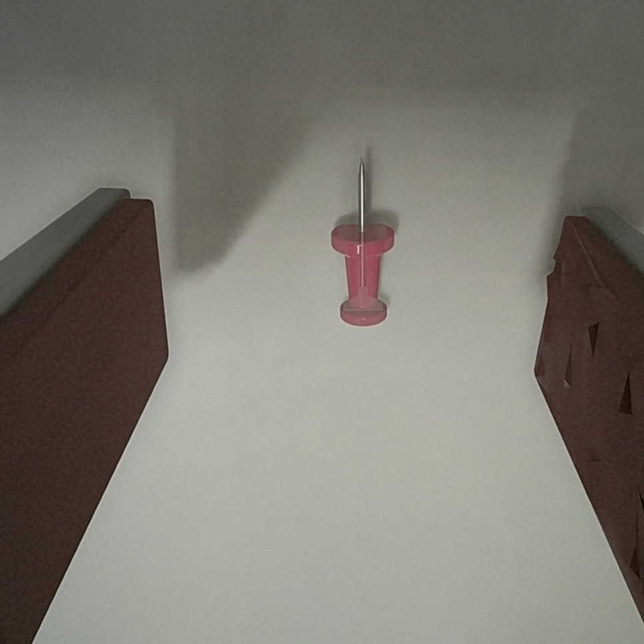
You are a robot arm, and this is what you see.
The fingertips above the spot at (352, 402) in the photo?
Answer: yes
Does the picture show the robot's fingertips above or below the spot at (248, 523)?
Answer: above
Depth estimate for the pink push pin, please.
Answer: 87 mm
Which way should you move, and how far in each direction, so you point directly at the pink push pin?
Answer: right by 1 mm / up by 2 mm
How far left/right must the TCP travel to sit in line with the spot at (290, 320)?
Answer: left by 9 mm
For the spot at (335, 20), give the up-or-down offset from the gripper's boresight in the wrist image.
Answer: up by 28 mm
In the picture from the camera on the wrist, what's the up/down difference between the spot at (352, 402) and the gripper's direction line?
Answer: down by 27 mm
